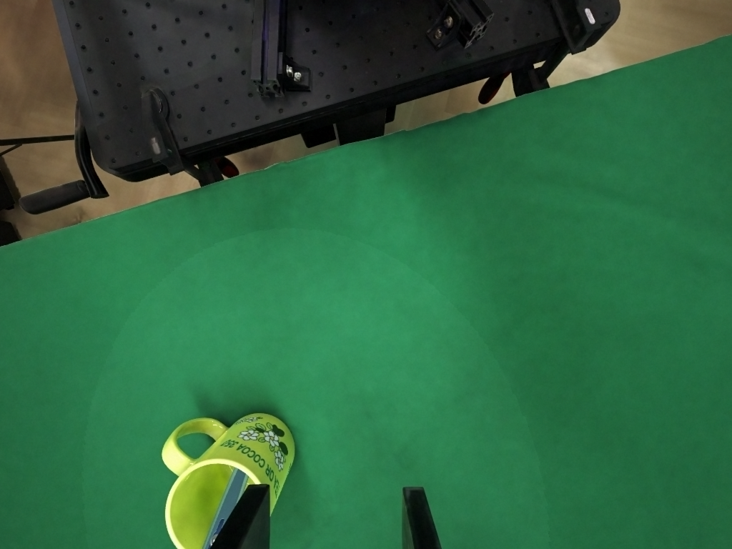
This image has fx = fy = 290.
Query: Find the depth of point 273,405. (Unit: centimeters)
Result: 34
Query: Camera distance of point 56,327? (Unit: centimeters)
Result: 34
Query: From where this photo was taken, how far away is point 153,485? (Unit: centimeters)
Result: 33
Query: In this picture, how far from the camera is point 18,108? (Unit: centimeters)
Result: 113
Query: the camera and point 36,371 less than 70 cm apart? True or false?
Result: True.
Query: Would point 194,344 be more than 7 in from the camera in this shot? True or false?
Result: True.
